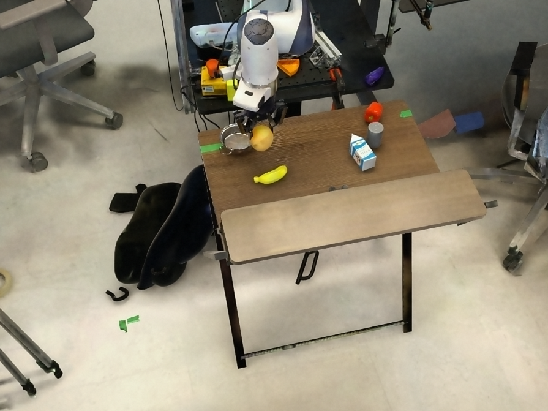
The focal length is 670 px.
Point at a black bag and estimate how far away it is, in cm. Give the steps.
Location: (195, 221)
Edges: (164, 223), (205, 244)
Size in the image = sqrt((205 - 164)^2 + (244 - 223)^2) = 46 px
True size ≈ 16.5 cm
Depth = focal length * true size / size in the image = 670 * 16.5 / 46 = 240.3 cm
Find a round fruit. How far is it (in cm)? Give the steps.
Location: (259, 142)
Edges: (259, 150), (265, 125)
Size in the image = sqrt((265 - 259)^2 + (150 - 125)^2) = 26 px
True size ≈ 6.8 cm
Depth = focal length * true size / size in the image = 670 * 6.8 / 26 = 175.2 cm
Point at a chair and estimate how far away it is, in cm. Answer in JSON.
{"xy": [532, 95], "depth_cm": 229.2}
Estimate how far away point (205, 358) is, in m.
2.273
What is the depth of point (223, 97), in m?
1.970
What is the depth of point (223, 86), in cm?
193.2
